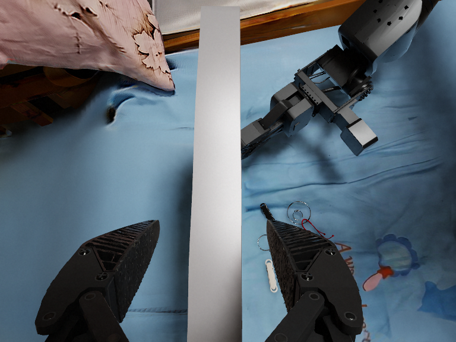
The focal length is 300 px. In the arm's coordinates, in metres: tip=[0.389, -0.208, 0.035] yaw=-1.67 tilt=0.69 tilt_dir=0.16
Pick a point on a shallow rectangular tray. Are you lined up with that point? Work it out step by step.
Shallow rectangular tray: pixel (220, 33)
Spot straight below the gripper: (224, 228)
Gap right in the picture ≈ 0.000 m
Gap up in the picture ≈ 0.181 m
Picture right, in the arm's axes = (cos(yaw), sin(yaw)) = (cos(-1.67), sin(-1.67)) = (-0.099, -0.995)
Picture up, in the arm's axes = (-sin(yaw), cos(yaw)) = (0.995, -0.099)
Move = gap right × picture right + gap up × picture up = 0.000 × (-0.099, -0.995) + 0.181 × (0.995, -0.099) = (0.180, -0.018) m
Target = tip + move = (0.389, -0.208) + (0.180, -0.018) = (0.569, -0.226) m
Distance to move = √(0.180² + (-0.018)²) = 0.181 m
Lined up (within 0.02 m)? 0.181 ≥ 0.02, so no
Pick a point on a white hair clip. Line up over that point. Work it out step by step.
White hair clip: pixel (271, 280)
Spot straight below the gripper: (224, 228)
Gap right in the picture ≈ 0.009 m
Gap up in the picture ≈ -0.032 m
Picture right, in the arm's axes = (cos(yaw), sin(yaw)) = (cos(-1.67), sin(-1.67)) = (-0.099, -0.995)
Picture up, in the arm's axes = (-sin(yaw), cos(yaw)) = (0.995, -0.099)
Move = gap right × picture right + gap up × picture up = 0.009 × (-0.099, -0.995) + (-0.032) × (0.995, -0.099) = (-0.033, -0.006) m
Target = tip + move = (0.389, -0.208) + (-0.033, -0.006) = (0.356, -0.214) m
Distance to move = √((-0.033)² + (-0.006)²) = 0.034 m
Lined up already (within 0.02 m)? 0.034 ≥ 0.02, so no
